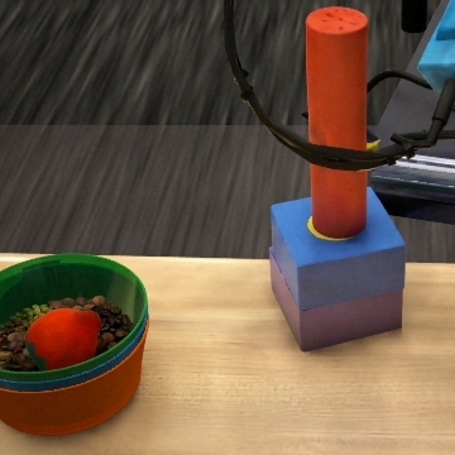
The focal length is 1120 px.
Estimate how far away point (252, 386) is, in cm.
74.3
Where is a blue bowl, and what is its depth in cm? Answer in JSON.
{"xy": [106, 368], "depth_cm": 67.9}
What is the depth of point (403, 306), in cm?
80.7
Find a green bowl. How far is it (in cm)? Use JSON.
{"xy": [75, 272], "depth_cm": 75.9}
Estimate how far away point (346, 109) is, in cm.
68.7
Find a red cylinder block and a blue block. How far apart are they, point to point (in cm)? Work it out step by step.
Red cylinder block: at (335, 86), depth: about 67.6 cm
Blue block: at (302, 252), depth: about 73.7 cm
Gap in the image plane: about 10.4 cm
Depth gap = 73.7 - 67.6 = 6.1 cm
Distance = sqrt(gap in the image plane^2 + depth gap^2) = sqrt(10.4^2 + 6.1^2) = 12.1 cm
